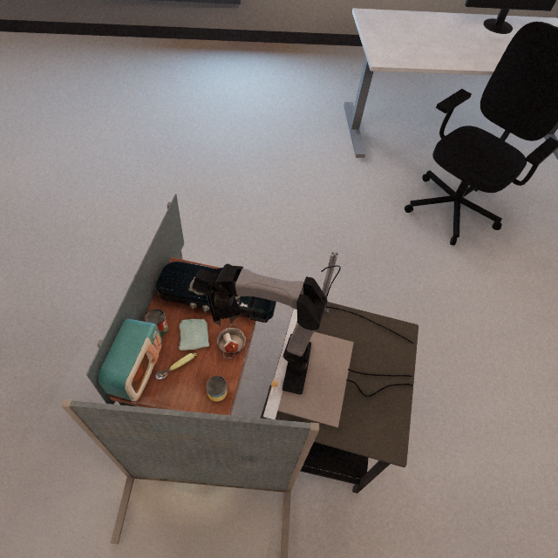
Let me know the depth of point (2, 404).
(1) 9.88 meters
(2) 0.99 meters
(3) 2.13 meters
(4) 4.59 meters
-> 3
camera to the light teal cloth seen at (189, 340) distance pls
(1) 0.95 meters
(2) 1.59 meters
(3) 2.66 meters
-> 2
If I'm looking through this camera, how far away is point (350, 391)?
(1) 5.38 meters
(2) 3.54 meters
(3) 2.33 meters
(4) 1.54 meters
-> 4
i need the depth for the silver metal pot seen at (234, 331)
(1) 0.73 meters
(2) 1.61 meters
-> 2
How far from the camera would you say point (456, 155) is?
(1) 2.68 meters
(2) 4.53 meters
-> 1
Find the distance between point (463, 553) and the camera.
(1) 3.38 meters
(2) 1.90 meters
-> 2
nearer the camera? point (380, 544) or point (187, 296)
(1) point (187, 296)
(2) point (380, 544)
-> 1
